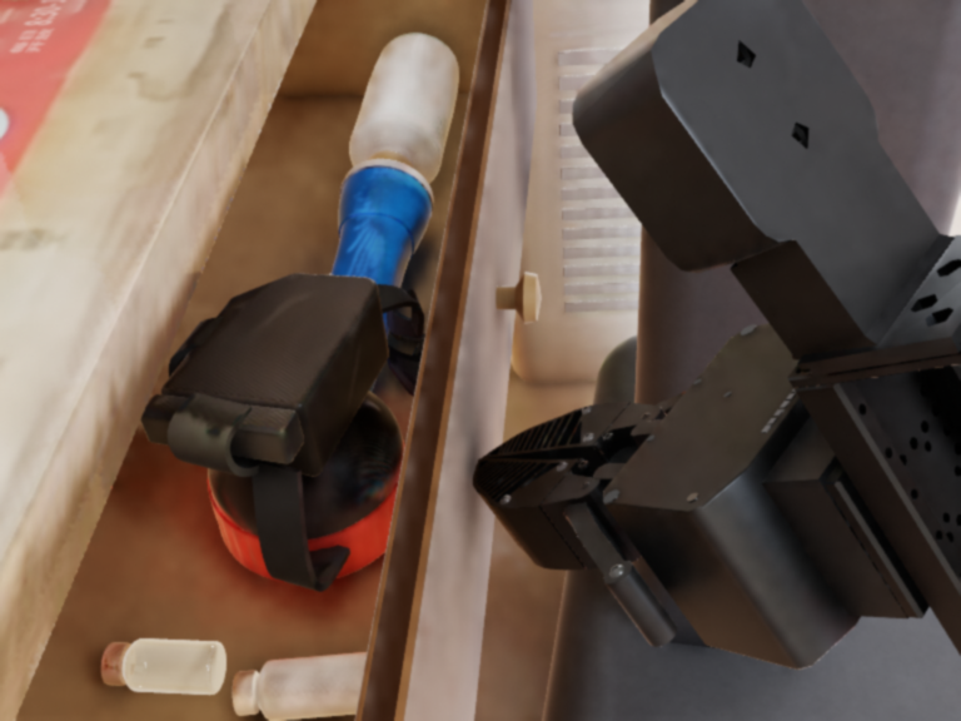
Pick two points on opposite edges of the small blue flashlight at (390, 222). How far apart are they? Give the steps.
Actual size: about 4.5 cm
Opposite edges: (338, 213), (426, 229)
Size in pixels = sqrt((426 - 338)^2 + (229 - 213)^2) = 89 px
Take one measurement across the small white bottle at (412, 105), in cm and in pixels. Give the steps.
Actual size: about 5.0 cm
Opposite edges: (365, 94), (452, 115)
Size in pixels = sqrt((452 - 365)^2 + (115 - 94)^2) = 89 px
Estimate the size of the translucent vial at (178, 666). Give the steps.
Actual size: about 4.4 cm
Opposite edges: (101, 663), (226, 668)
Size in pixels = sqrt((226 - 101)^2 + (668 - 663)^2) = 125 px
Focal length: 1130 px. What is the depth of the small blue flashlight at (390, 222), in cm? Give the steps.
Depth = focal length * actual size / size in pixels = 1130 * 4.5 / 89 = 57.1 cm
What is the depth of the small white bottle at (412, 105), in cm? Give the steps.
Depth = focal length * actual size / size in pixels = 1130 * 5.0 / 89 = 63.5 cm
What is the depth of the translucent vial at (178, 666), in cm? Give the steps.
Depth = focal length * actual size / size in pixels = 1130 * 4.4 / 125 = 39.8 cm
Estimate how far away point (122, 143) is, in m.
0.390
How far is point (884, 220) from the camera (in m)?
0.232
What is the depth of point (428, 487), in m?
0.377
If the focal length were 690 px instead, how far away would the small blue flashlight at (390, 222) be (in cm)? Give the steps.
Depth = focal length * actual size / size in pixels = 690 * 4.5 / 89 = 34.9 cm
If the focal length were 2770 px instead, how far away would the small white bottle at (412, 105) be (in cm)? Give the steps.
Depth = focal length * actual size / size in pixels = 2770 * 5.0 / 89 = 155.6 cm
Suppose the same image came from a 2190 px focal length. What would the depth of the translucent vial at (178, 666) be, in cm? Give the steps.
Depth = focal length * actual size / size in pixels = 2190 * 4.4 / 125 = 77.1 cm
